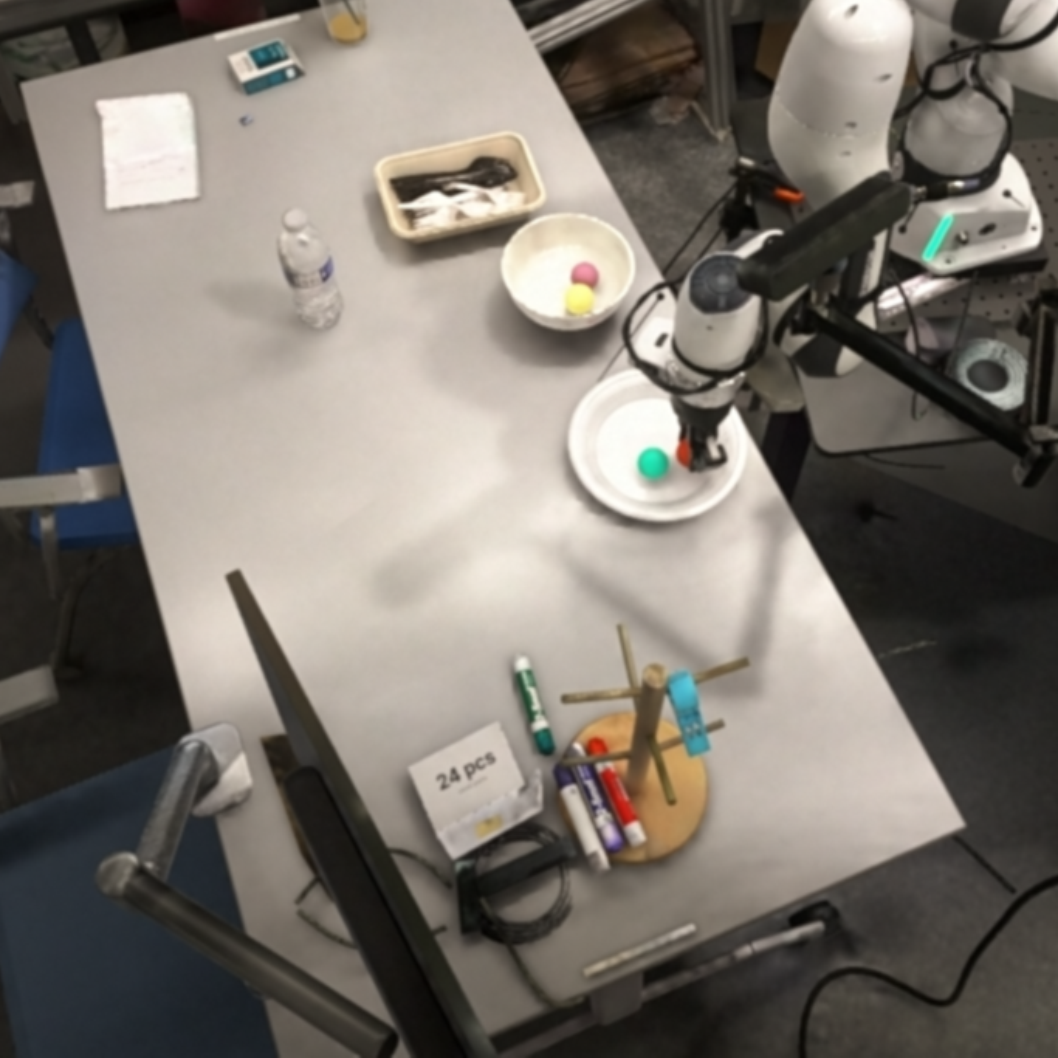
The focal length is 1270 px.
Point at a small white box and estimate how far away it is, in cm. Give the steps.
Pixel: (459, 803)
Edge pixels: (427, 815), (517, 768)
Size in pixels = sqrt((517 - 427)^2 + (815 - 768)^2) = 102 px
True size: about 10.8 cm
Depth = focal length * true size / size in pixels = 1270 * 10.8 / 102 = 134.5 cm
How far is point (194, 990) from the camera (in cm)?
158.1
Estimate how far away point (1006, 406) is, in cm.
155.3
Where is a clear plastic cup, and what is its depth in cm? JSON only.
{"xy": [347, 0], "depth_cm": 192.4}
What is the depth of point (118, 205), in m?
1.823
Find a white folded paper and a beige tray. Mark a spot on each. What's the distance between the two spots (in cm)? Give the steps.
White folded paper: pixel (147, 157), depth: about 187.3 cm
Beige tray: pixel (388, 168), depth: about 182.6 cm
Gap in the image plane: about 36.2 cm
Depth gap = 187.3 - 182.6 = 4.7 cm
Distance = sqrt(gap in the image plane^2 + depth gap^2) = sqrt(36.2^2 + 4.7^2) = 36.5 cm
